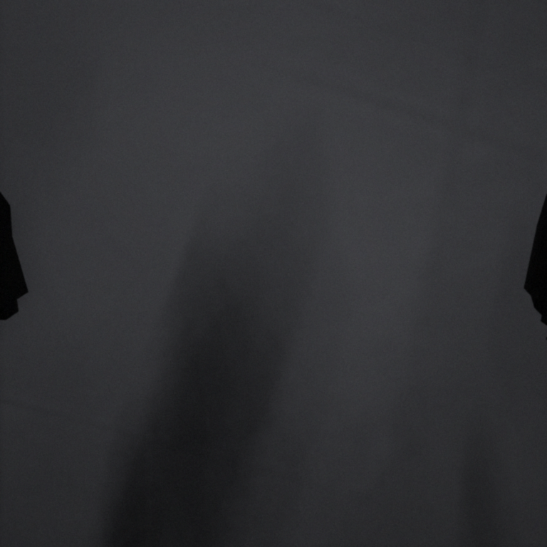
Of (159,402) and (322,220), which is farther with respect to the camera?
(322,220)

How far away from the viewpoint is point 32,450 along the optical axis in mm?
131

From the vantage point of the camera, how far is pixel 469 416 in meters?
0.150

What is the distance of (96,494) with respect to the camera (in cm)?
13.0

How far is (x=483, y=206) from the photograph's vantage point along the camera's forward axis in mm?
170

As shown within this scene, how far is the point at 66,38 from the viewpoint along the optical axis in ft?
0.538

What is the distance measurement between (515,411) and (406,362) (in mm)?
35

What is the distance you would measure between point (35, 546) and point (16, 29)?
147 mm

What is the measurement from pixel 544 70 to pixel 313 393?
14.5cm

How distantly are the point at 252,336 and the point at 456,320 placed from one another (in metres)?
0.062

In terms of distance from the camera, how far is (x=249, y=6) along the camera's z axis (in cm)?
17.8

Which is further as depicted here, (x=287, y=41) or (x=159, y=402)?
(x=287, y=41)

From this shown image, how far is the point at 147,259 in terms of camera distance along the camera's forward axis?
5.84 inches

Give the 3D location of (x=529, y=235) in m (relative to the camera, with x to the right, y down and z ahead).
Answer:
(0.083, -0.012, 0.169)

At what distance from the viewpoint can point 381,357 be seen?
15.1cm

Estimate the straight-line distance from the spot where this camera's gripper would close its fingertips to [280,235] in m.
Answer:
0.076

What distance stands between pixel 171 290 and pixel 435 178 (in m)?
0.092

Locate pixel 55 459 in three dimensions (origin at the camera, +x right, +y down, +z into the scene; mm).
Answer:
(-54, 46, 131)

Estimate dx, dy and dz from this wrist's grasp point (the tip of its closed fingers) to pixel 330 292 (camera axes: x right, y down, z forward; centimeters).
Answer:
(1.7, 1.3, 7.4)

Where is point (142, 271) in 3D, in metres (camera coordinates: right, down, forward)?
(-0.037, -0.001, 0.147)

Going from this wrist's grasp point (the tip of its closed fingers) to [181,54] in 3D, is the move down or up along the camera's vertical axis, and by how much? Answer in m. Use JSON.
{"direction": "up", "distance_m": 0.063}

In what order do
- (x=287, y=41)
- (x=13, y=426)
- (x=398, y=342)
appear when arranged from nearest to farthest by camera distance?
(x=13, y=426) < (x=398, y=342) < (x=287, y=41)

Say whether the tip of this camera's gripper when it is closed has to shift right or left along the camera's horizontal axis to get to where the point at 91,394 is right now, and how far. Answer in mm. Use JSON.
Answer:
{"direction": "left", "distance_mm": 47}

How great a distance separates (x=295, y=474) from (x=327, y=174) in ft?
0.292

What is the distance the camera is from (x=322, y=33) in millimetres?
179

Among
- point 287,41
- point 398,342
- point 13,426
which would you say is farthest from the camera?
point 287,41
